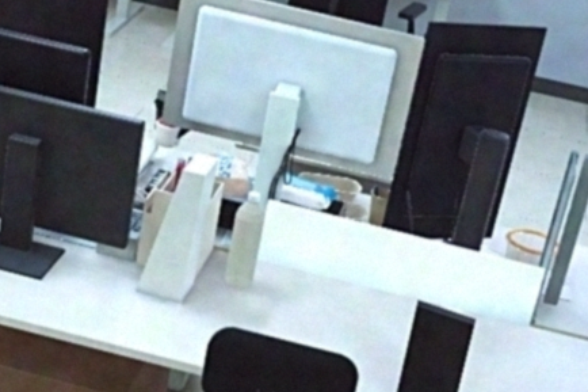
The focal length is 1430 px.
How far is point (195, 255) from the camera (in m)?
3.511
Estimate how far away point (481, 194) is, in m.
3.735
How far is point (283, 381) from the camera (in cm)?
260.0
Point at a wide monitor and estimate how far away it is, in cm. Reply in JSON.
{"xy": [294, 57], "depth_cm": 368.5}
